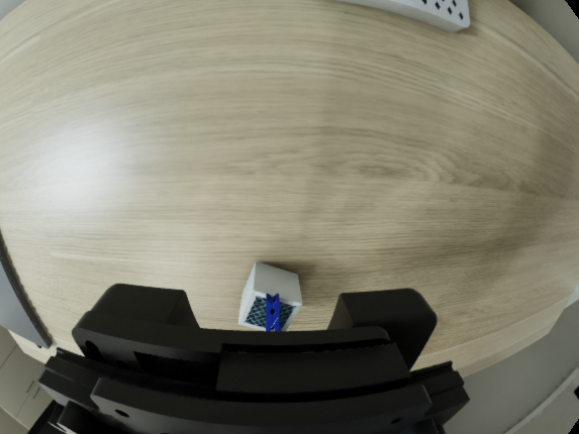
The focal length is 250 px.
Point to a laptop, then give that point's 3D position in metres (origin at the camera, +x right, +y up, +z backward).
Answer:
[19, 320], at (-0.448, -0.174, -0.211)

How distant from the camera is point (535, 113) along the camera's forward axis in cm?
16.5

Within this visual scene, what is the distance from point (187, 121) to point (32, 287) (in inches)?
13.16

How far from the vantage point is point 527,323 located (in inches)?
12.73

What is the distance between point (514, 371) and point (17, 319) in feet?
7.377

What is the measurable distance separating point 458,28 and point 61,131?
34.6 centimetres

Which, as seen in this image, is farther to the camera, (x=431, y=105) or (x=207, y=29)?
(x=431, y=105)

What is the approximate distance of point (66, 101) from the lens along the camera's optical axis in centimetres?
13.6

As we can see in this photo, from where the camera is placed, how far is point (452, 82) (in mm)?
156

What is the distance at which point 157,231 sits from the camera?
18.8 cm

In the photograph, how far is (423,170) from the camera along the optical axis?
0.184 metres

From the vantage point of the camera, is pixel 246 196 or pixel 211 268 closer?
pixel 246 196

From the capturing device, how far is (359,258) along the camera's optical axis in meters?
0.212

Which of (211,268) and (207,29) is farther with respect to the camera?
(211,268)

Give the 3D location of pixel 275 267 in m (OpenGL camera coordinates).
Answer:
(-0.012, -0.043, -0.206)

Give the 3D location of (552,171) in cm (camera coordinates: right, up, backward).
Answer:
(34.7, 6.1, -19.4)

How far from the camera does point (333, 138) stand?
0.562 feet

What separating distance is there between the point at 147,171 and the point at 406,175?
0.205 metres
